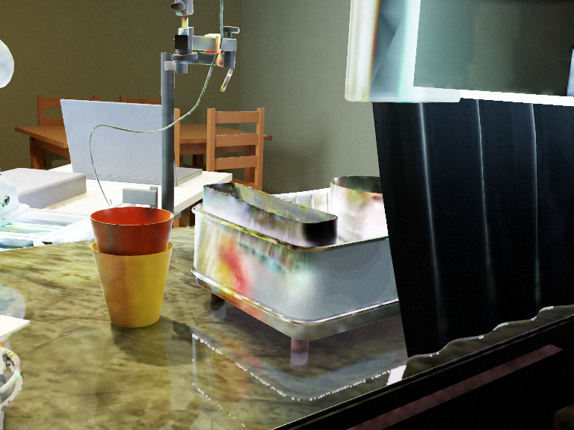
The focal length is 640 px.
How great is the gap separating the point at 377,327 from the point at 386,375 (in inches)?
4.65

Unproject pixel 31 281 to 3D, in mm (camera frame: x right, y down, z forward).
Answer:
(-326, 85, 814)

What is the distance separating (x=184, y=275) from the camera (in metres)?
0.865

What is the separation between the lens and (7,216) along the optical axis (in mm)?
1392

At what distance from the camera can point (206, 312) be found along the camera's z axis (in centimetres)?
74.1

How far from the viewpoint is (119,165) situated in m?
2.053

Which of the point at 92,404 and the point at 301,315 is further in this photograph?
the point at 301,315

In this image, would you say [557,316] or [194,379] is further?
[557,316]

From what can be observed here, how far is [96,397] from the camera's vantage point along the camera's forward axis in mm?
542

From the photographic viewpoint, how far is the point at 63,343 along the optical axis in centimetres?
64.3

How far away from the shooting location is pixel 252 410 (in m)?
0.533

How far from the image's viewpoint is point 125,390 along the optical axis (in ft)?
1.827

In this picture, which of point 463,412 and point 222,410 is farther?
point 463,412

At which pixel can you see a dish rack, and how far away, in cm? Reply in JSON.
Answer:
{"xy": [301, 275], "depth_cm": 61.3}

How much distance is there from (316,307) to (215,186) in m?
0.219

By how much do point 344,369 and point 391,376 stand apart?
44mm

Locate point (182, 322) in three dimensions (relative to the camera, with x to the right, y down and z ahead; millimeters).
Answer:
(-115, 119, 708)

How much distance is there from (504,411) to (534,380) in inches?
2.32
